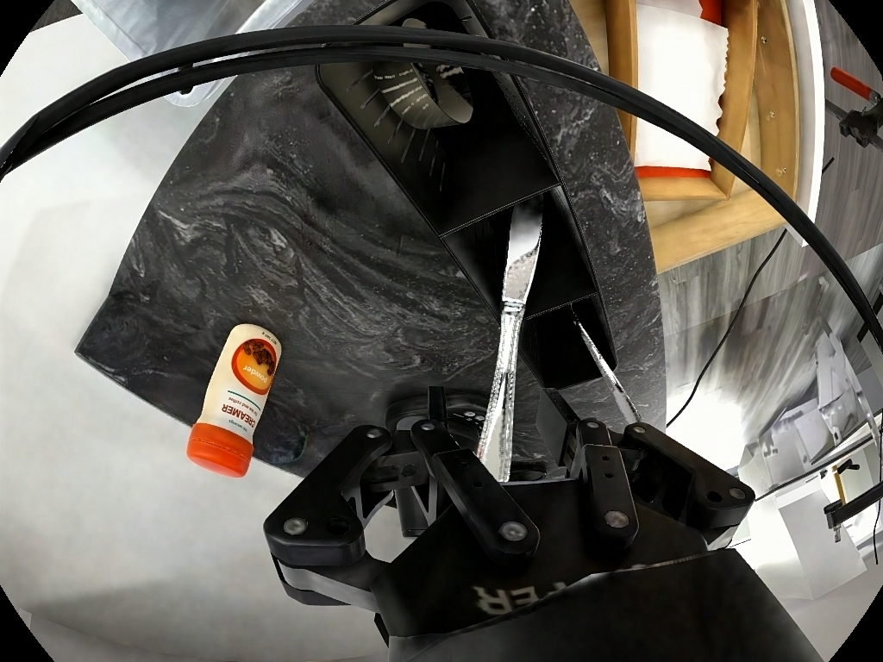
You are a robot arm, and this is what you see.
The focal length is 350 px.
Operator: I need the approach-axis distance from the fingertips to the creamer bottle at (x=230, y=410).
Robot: The forward distance from the fingertips along the gripper's pointing direction to the creamer bottle at (x=230, y=410) is 0.137 m.
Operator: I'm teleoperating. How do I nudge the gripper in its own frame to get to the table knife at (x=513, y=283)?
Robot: The fingertips will meet the table knife after a gripper-frame move of 0.017 m right, 0.054 m up and 0.039 m forward.
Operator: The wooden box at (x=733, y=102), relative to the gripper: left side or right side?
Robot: Relative to my fingers, the wooden box at (x=733, y=102) is on my right.
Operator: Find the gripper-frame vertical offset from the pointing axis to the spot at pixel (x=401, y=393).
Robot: The gripper's vertical error to the spot at pixel (x=401, y=393), expressed in its own frame, is 0.131 m down.
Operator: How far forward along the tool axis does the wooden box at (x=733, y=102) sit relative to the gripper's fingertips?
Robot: The fingertips would draw even with the wooden box at (x=733, y=102) after a forward move of 0.124 m.
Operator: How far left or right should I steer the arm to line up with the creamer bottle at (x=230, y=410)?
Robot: Lining my fingers up with the creamer bottle at (x=230, y=410) takes a sideways move of 0.239 m left.
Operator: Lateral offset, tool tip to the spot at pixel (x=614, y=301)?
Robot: The left/right gap between the gripper fingers and the spot at pixel (x=614, y=301) measures 0.162 m right.
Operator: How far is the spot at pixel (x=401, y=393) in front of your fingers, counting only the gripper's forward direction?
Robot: The forward offset of the spot at pixel (x=401, y=393) from the gripper's fingertips along the tool axis is 0.309 m.
